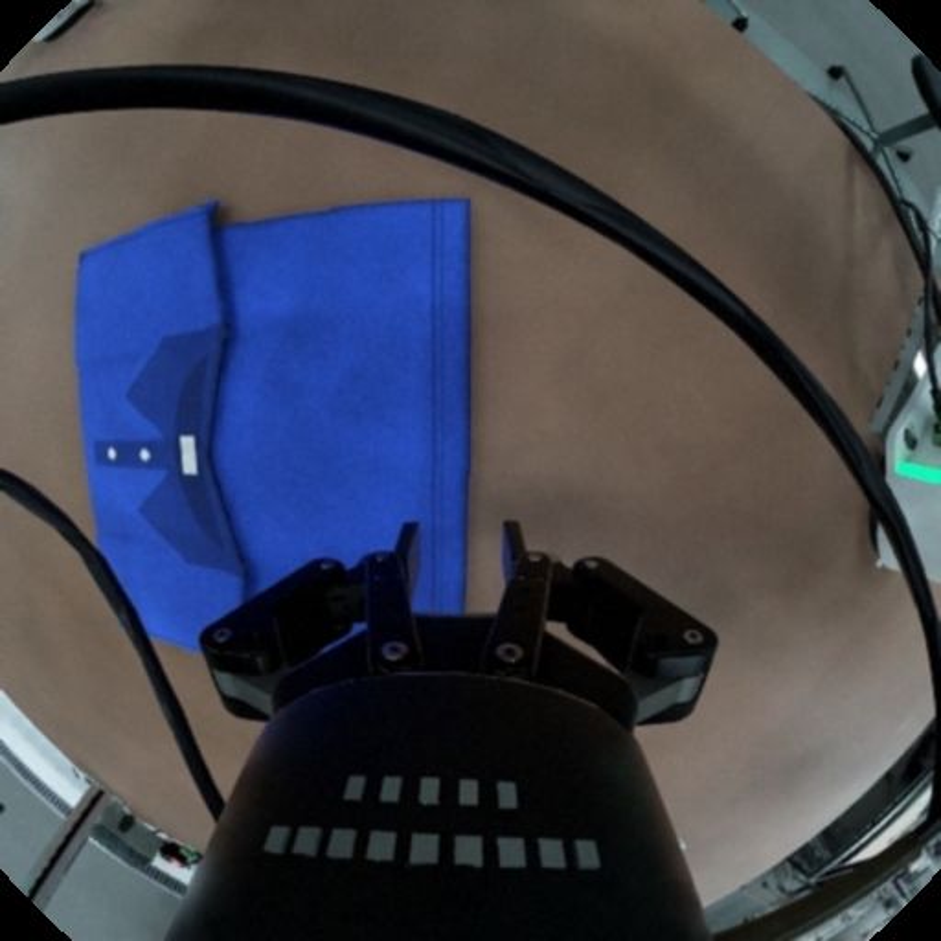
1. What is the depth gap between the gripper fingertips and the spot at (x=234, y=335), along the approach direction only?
48 mm in the pointing direction.
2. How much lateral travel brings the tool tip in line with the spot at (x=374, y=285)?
I'd say 47 mm to the left.
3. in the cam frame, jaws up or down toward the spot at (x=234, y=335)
Head up to aim at the spot at (x=234, y=335).
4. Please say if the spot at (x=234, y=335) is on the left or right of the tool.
Left.
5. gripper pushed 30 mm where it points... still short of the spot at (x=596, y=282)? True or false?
true
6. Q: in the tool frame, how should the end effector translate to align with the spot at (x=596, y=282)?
That's 73 mm to the right and 124 mm up.
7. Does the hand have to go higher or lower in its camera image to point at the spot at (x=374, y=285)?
Camera frame says up.
